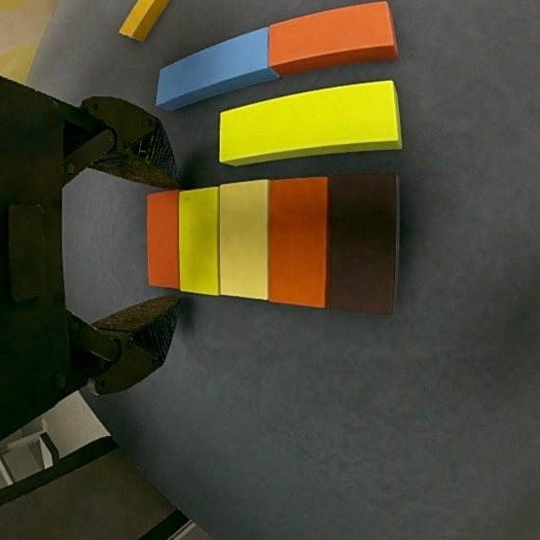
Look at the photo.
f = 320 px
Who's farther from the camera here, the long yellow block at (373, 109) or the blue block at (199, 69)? blue block
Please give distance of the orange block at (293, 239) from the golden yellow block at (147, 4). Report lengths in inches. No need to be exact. 9
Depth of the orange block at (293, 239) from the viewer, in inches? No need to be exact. 6
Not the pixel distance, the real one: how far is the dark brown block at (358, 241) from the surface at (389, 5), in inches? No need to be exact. 5
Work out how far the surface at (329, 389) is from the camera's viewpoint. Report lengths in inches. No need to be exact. 6
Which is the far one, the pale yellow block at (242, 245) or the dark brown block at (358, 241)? pale yellow block
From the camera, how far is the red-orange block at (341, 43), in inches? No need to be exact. 5
